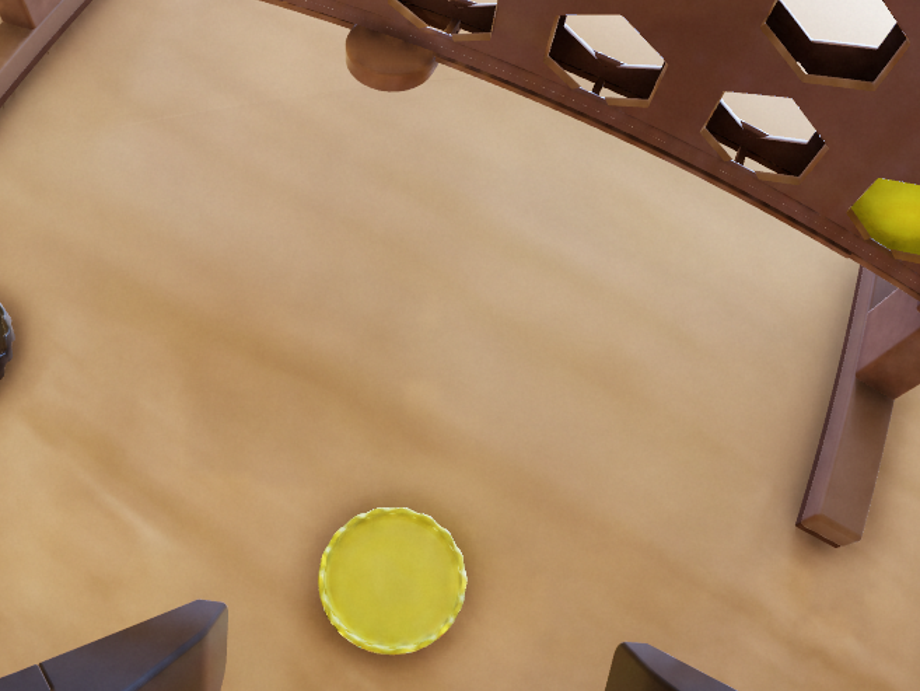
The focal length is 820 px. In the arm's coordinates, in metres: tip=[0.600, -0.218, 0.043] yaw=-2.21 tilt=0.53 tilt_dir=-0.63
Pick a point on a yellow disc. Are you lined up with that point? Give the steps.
Yellow disc: pixel (366, 569)
Where the gripper would land: (393, 670)
Error right in the picture ≈ -0.008 m
Error up in the picture ≈ 0.021 m
Picture right, in the arm's axes = (cos(yaw), sin(yaw)) = (cos(-2.21), sin(-2.21)) = (-0.597, -0.803)
Picture up, in the arm's axes = (-sin(yaw), cos(yaw)) = (0.803, -0.597)
Move = error right × picture right + error up × picture up = -0.008 × (-0.597, -0.803) + 0.021 × (0.803, -0.597) = (0.022, -0.006) m
New position = tip + move = (0.600, -0.218) + (0.022, -0.006) = (0.622, -0.224) m
Distance to move = √(0.022² + (-0.006)²) = 0.023 m
Lined up (within 0.02 m)? 0.023 ≥ 0.02, so no
